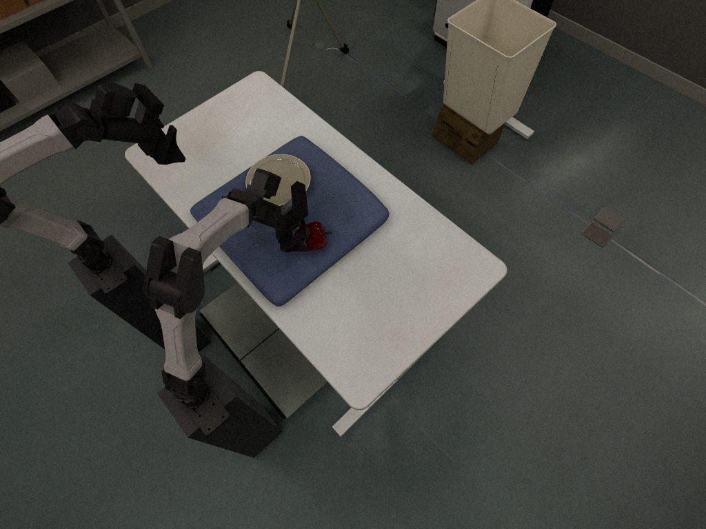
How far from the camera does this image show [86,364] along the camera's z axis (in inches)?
72.48

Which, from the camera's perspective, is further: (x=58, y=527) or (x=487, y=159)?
(x=487, y=159)

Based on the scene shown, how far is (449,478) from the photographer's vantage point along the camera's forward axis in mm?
1619

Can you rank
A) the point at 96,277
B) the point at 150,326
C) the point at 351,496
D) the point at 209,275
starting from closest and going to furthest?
1. the point at 96,277
2. the point at 150,326
3. the point at 351,496
4. the point at 209,275

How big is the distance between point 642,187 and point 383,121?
141.2 centimetres

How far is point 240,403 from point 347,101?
1973 millimetres

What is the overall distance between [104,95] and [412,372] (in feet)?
4.71

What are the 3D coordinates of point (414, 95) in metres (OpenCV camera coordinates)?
(0.365, -1.011, 2.572)

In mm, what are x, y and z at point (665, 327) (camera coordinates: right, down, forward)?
(1367, 276, 1882)

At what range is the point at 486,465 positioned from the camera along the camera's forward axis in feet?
5.37

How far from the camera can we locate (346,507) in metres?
1.58

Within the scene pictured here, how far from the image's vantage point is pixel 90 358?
6.076 feet

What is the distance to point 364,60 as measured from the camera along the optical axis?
2722 mm

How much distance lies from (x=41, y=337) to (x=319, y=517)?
1428mm

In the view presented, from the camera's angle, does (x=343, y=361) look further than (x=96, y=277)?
No

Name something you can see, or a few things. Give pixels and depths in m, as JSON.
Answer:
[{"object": "brown box", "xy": [462, 135], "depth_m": 2.233}, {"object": "beige bin", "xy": [493, 87], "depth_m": 1.860}]

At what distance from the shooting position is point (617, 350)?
6.025 ft

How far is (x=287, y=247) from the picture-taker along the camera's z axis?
42.95 inches
